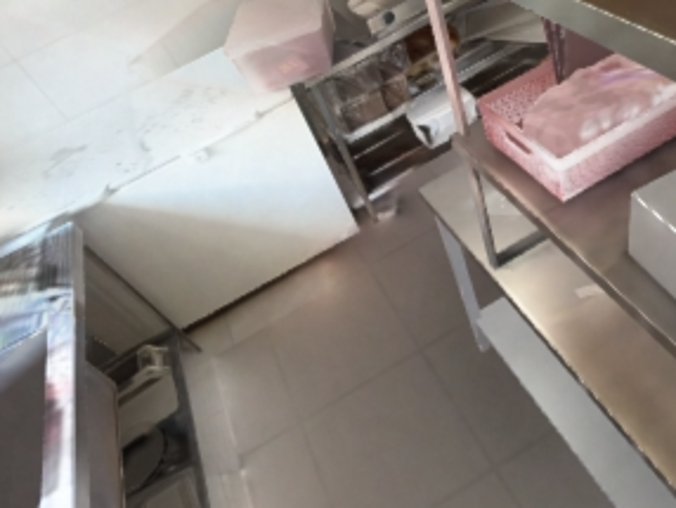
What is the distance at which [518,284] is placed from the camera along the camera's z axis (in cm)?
119.9

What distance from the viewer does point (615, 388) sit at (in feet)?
3.120

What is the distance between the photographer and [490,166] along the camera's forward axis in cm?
90.5

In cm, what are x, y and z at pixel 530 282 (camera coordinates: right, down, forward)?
(55.1, 6.4, 118.9)

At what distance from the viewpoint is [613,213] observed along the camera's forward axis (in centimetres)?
72.9

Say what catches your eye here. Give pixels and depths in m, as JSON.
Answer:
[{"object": "pink plastic basket", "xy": [582, 166], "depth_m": 0.741}]

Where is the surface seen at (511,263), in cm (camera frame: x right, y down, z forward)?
(52.7, 2.0, 124.6)

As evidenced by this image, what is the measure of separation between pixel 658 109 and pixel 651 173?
3.85 inches

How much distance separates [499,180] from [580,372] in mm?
456

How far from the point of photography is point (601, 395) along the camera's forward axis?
955 mm

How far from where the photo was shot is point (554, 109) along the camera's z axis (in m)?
0.793

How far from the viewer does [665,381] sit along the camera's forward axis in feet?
3.003

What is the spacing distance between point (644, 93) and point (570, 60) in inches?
5.92

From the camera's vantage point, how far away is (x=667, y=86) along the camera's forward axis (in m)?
0.727
